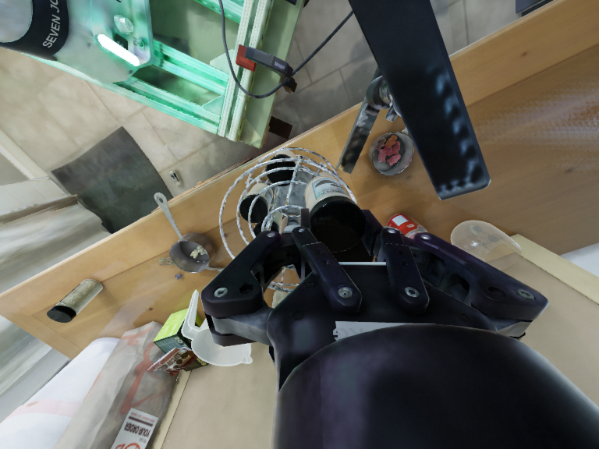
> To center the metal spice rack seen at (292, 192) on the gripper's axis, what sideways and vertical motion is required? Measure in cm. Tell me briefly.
You'd move 4.4 cm left and 4.9 cm down.
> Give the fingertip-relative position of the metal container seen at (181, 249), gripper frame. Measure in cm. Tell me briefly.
30.4 cm left, 18.8 cm down and 23.2 cm forward, gripper frame.
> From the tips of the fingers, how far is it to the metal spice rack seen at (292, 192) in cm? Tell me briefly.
Close to 23.7 cm.
